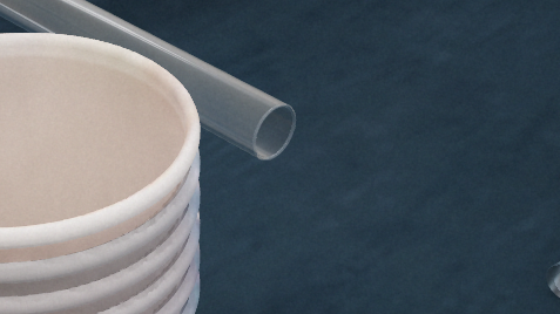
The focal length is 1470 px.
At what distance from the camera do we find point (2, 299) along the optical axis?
10.60 inches

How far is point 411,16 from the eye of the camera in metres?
0.596

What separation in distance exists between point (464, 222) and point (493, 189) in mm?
23

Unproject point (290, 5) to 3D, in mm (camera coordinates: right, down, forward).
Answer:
(4, -62, 601)

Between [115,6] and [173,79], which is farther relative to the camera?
[115,6]

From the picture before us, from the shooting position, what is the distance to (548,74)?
1.840 feet

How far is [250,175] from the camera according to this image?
1.634 feet

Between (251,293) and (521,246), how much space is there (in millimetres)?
90

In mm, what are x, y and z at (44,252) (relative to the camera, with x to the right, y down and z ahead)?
(-43, 17, 267)

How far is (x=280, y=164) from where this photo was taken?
19.84 inches

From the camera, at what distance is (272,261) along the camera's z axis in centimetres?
45.9

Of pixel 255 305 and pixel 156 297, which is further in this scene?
pixel 255 305

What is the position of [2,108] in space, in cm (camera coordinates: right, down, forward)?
(-6.2, -1.1, 32.6)

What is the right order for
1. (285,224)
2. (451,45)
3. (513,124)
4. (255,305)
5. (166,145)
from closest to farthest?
1. (166,145)
2. (255,305)
3. (285,224)
4. (513,124)
5. (451,45)

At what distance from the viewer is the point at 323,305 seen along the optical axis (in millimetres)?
442

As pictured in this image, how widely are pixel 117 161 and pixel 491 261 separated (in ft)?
0.565

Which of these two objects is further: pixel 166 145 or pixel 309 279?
pixel 309 279

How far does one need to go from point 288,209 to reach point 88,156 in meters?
0.159

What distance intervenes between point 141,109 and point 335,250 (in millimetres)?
160

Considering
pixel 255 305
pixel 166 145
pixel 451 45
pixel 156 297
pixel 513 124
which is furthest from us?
pixel 451 45

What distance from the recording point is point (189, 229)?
29.2cm

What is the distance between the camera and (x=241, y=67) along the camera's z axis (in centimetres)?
55.8

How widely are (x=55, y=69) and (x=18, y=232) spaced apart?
0.231 feet
